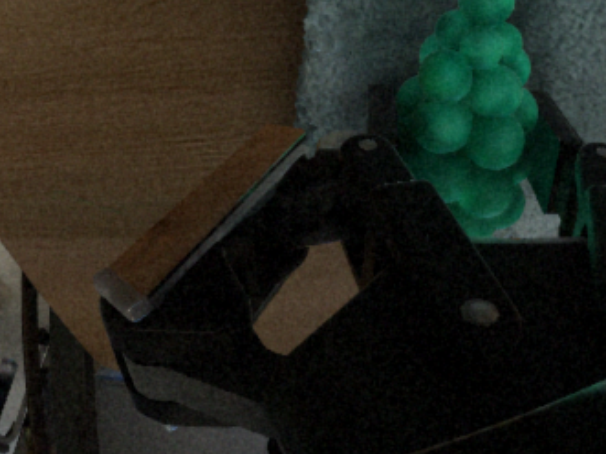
Q: If you stretched a string from the point at (577, 302) straight to the point at (551, 21), how long would it be?
A: 9.6 cm
Q: Could you estimate how far the point at (551, 21) is from the camera?
A: 14.4 cm
Q: Give me the range from the camera to the point at (304, 357).
A: 7.8 cm
Q: Compared with the point at (163, 281), is the point at (226, 145) closer to the camera?
A: No
